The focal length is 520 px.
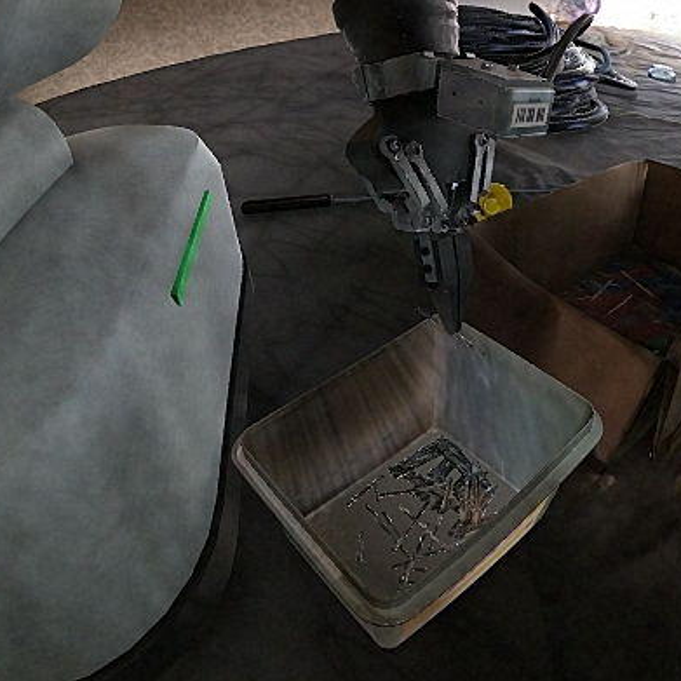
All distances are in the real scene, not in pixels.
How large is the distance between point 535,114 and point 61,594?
0.304 meters

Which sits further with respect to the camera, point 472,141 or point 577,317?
point 577,317

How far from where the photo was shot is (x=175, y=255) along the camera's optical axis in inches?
12.37

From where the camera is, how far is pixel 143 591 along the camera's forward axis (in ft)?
0.770

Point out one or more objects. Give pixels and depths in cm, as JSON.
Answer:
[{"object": "brown cardboard box", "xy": [666, 216], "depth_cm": 57.1}, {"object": "translucent plastic container", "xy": [451, 387], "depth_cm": 41.7}, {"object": "thin pole", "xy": [298, 204], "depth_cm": 83.4}]

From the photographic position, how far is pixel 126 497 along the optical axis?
0.699 ft

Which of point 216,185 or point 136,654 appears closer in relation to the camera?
point 136,654

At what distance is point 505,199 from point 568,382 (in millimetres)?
463

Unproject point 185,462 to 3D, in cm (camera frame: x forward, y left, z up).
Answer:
(27.2, 8.5, -6.8)

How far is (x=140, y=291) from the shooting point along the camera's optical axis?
25.8cm

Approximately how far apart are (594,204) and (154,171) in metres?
0.477

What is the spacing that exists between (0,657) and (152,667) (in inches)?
3.92

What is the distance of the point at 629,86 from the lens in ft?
3.963

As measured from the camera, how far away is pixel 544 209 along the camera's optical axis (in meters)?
0.493

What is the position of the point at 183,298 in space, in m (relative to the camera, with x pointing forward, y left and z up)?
(0.305, 0.096, 0.026)

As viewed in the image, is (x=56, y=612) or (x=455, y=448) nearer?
(x=56, y=612)

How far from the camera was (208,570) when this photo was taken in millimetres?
287

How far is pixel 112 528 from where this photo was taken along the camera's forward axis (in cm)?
20.7
